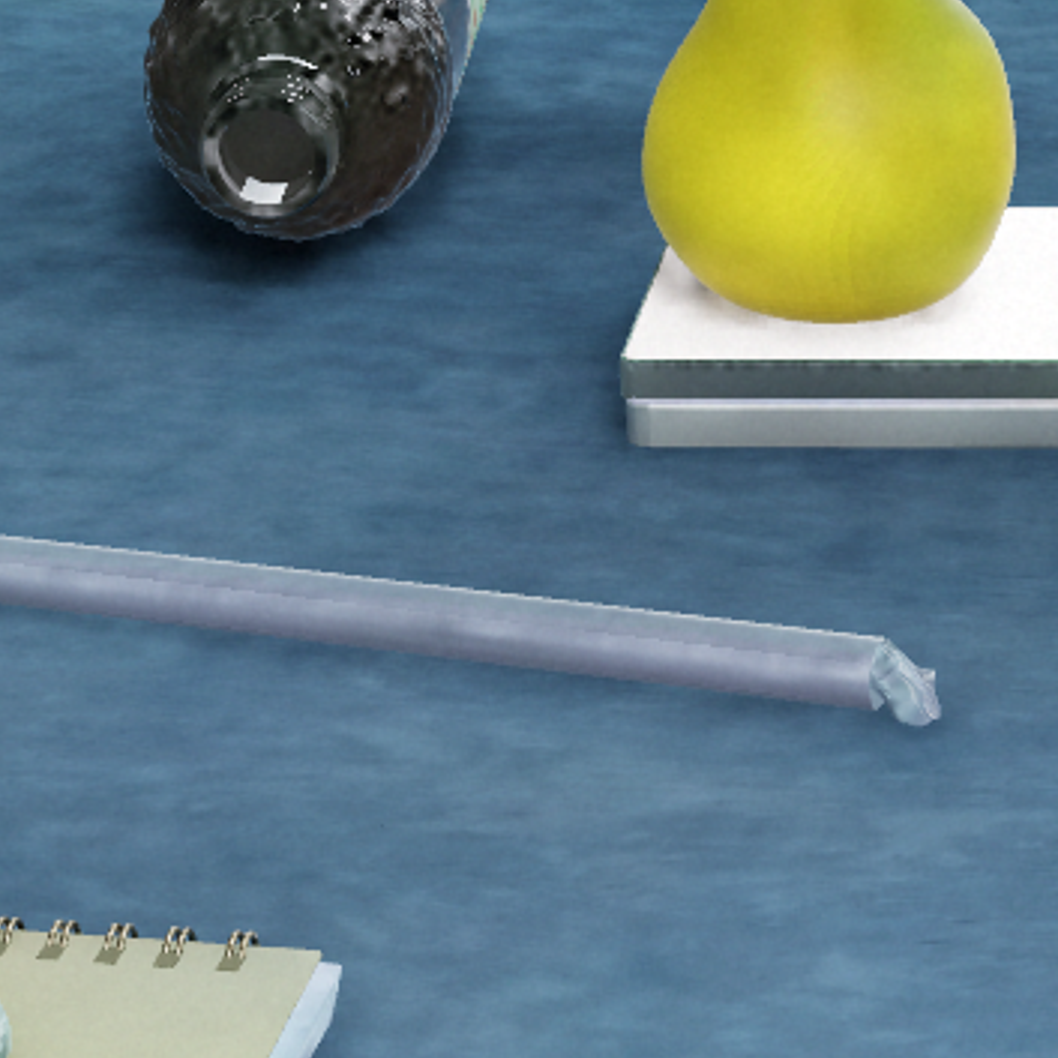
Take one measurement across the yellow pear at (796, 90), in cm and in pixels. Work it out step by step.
Physical span ≈ 7.0 cm
Endpoints: (641, 170), (964, 5)
Span in the image = sqrt((964 - 641)^2 + (170 - 5)^2) = 363 px
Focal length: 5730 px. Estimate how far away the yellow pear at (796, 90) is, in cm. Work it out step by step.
Distance = focal length * physical span / span in the image = 5730 * 7.0 / 363 = 110.5 cm
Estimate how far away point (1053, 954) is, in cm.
85.2
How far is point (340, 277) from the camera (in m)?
1.197
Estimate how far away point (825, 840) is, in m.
0.898
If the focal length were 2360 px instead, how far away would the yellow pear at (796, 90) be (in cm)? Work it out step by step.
Distance = focal length * physical span / span in the image = 2360 * 7.0 / 363 = 45.5 cm
